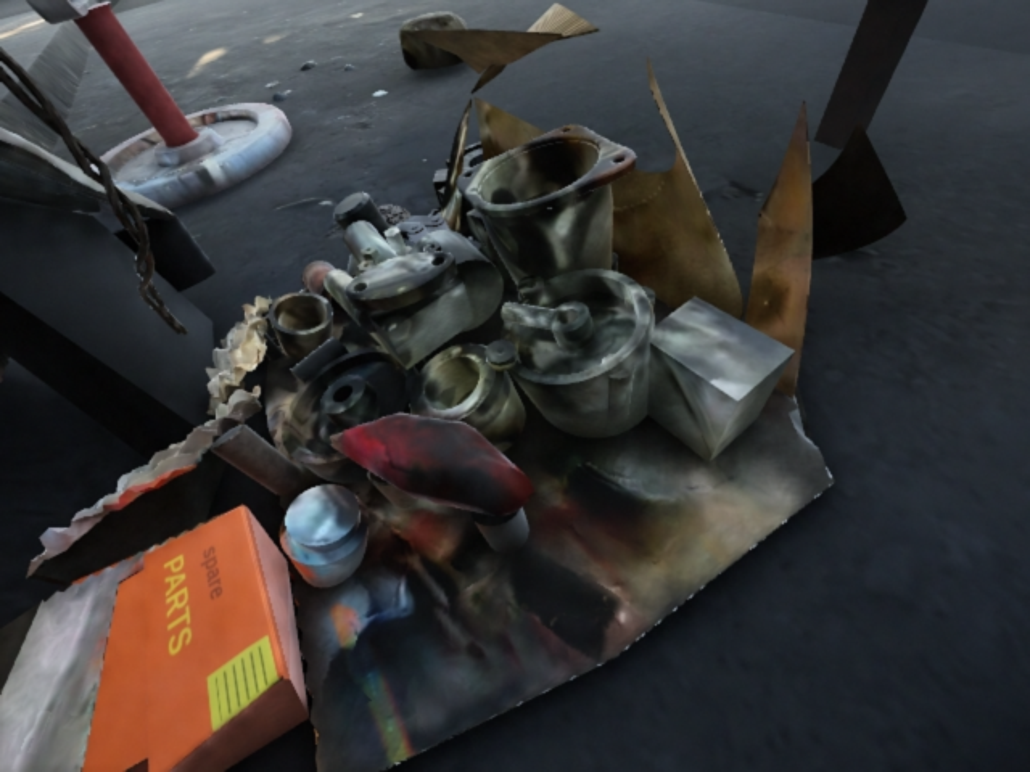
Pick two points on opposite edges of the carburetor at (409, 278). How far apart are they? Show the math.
Real span ~ 7.6 cm
Edge pixels: (351, 223), (464, 331)
Apparent span = sqrt((464 - 351)**2 + (331 - 223)**2) = 156 px
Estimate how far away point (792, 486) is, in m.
0.155
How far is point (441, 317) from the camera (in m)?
0.185
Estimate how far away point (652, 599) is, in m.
0.139
